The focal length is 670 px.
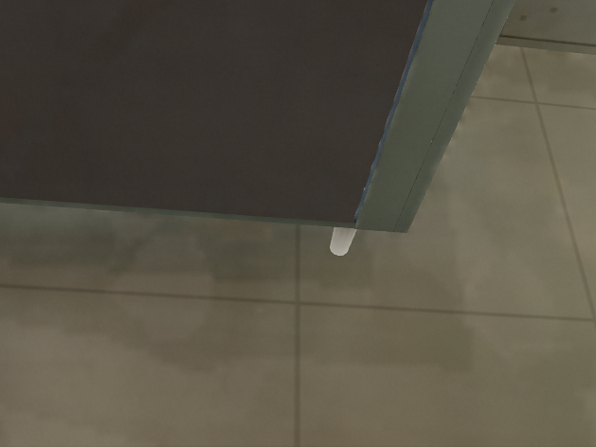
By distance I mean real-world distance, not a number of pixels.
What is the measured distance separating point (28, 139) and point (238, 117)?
21.4cm

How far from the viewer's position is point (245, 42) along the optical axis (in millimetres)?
576

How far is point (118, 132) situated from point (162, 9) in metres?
0.161

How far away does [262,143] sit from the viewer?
26.89 inches

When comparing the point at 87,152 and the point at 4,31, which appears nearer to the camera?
the point at 4,31

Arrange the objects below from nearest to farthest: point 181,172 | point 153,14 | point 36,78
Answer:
1. point 153,14
2. point 36,78
3. point 181,172

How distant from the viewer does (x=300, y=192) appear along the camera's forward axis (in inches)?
29.55

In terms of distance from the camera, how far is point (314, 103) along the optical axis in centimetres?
63.6

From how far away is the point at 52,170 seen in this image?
0.721m

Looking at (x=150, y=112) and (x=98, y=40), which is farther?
(x=150, y=112)

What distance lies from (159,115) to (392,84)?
0.732 feet

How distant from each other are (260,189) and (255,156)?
5.7cm

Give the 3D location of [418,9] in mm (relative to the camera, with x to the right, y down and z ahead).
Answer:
(98, -174, 547)

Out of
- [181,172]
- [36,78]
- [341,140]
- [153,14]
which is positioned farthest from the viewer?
[181,172]

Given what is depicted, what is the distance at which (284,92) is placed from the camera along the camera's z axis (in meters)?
0.624

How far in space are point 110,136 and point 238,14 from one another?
204 mm

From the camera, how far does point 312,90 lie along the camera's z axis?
62.2cm

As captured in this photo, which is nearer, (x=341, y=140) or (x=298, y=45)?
(x=298, y=45)

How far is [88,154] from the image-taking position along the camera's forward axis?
2.294 feet

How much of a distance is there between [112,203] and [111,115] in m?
0.146

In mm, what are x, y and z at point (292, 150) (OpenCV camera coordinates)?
(-6, -75, 691)

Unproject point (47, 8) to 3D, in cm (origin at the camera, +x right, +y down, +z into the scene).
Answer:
(-20.2, -17.3, 55.0)

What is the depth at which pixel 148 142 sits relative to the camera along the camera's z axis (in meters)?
0.683
